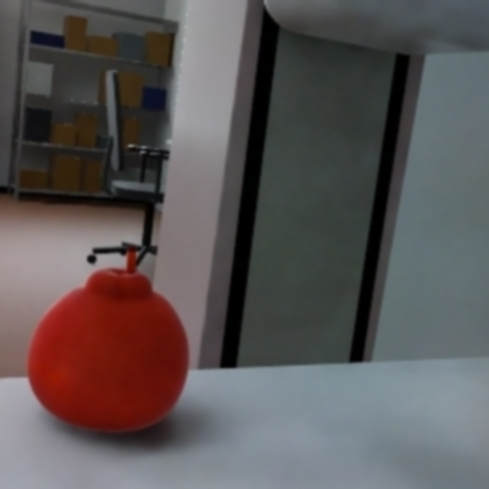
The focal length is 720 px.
Edge to edge, the red round toy @ x=113, y=367 spans 8.1 centimetres.
The z-distance from the camera to the red round toy @ x=113, y=367 is 34.5 centimetres.
